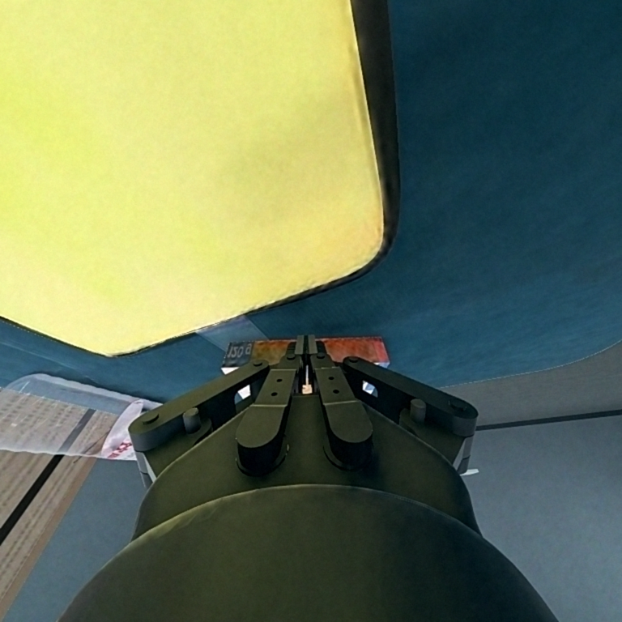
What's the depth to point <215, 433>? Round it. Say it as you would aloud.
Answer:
Six centimetres.
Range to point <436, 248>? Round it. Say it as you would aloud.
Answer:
Twelve centimetres.
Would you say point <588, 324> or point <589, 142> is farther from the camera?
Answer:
Point <588, 324>.
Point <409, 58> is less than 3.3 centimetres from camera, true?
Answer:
Nope.
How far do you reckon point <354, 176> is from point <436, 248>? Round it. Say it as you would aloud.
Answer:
Seven centimetres.
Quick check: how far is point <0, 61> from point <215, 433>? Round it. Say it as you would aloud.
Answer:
Fourteen centimetres.
